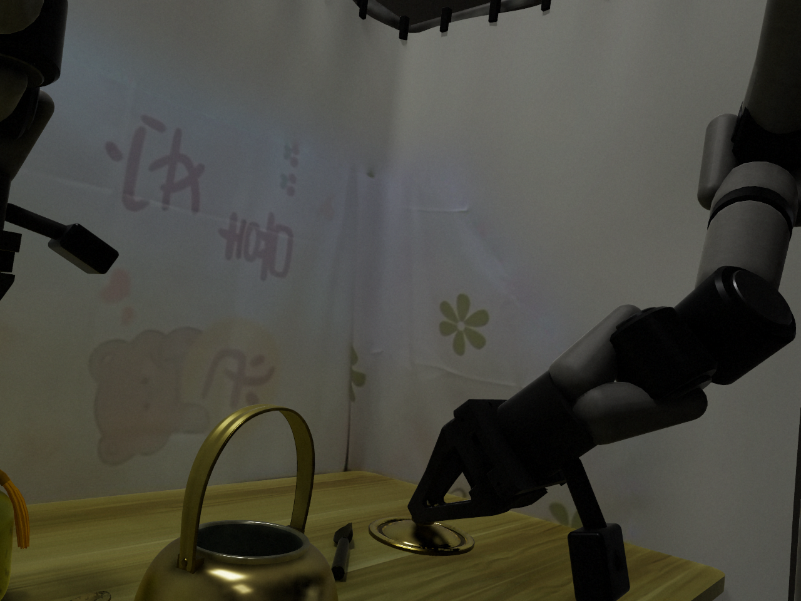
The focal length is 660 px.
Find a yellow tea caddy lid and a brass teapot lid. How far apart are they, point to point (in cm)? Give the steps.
Yellow tea caddy lid: pixel (14, 498), depth ≈ 51.0 cm
Brass teapot lid: pixel (447, 534), depth ≈ 47.9 cm
Offset across the image ≈ 33.1 cm
Depth offset = 51.0 − 47.9 = 3.1 cm
Straight-line distance = √(offset across the image² + depth offset²) = √(33.1² + 3.1²) = 33.2 cm
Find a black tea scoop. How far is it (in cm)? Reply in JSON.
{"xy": [338, 561], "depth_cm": 63.1}
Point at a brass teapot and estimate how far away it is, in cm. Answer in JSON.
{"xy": [234, 563], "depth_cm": 38.9}
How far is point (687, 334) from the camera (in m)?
0.417
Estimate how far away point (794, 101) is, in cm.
56.8
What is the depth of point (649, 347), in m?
0.413
